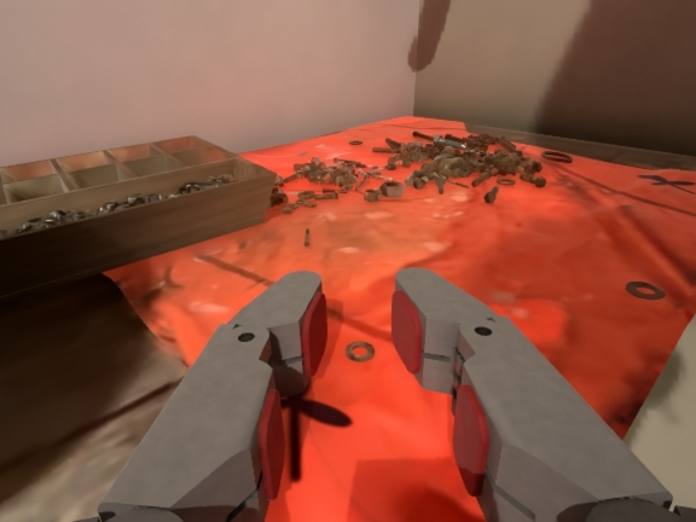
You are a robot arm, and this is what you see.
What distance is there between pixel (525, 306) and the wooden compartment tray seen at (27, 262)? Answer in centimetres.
30.3 centimetres.
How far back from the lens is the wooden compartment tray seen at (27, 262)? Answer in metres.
0.254 metres.
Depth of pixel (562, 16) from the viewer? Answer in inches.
22.8 inches.
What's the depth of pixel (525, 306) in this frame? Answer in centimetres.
25.0 centimetres.
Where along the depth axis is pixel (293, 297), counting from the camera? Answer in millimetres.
176 millimetres.
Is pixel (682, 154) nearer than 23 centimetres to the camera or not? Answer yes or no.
No.
